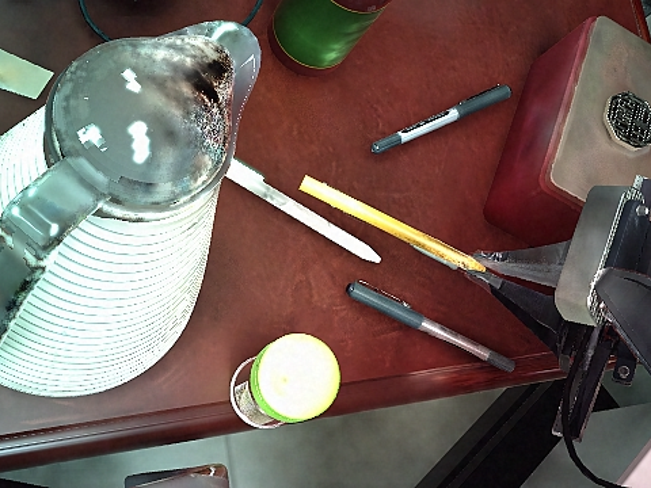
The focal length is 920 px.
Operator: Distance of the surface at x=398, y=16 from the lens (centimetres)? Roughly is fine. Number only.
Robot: 71
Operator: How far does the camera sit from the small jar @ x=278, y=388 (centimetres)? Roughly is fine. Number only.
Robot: 52
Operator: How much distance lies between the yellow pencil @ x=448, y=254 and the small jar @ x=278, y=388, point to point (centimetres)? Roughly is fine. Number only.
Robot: 13
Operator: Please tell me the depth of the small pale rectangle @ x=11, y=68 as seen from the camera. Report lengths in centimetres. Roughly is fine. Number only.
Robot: 59
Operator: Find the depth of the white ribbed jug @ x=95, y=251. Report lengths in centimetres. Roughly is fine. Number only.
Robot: 39
